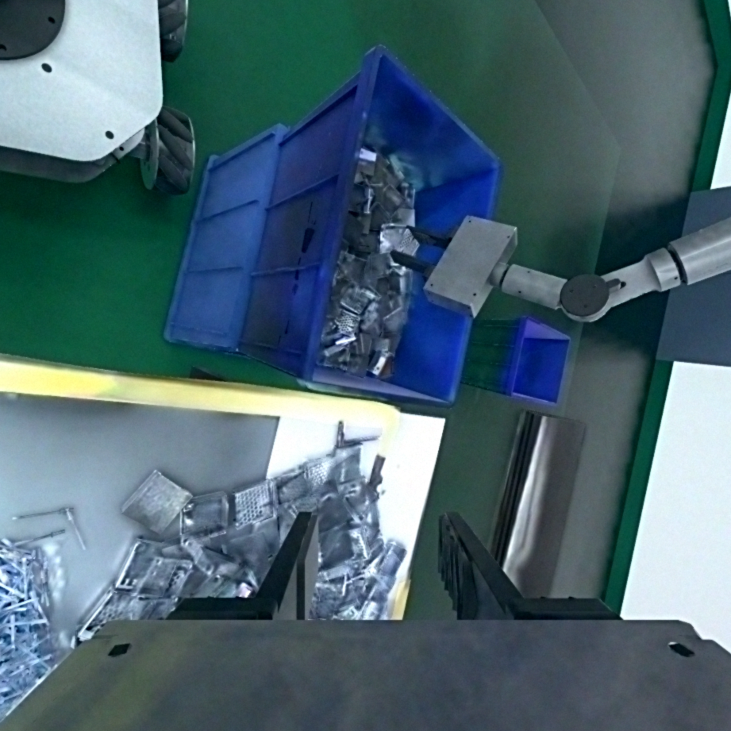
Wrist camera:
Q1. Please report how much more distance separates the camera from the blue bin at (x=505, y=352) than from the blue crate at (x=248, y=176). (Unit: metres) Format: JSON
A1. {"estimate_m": 0.880}

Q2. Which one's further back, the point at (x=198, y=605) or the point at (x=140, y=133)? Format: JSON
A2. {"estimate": "point at (x=140, y=133)"}

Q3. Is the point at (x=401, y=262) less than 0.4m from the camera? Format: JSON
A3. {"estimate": false}

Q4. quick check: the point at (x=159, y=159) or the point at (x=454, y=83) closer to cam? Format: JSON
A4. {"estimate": "point at (x=159, y=159)"}

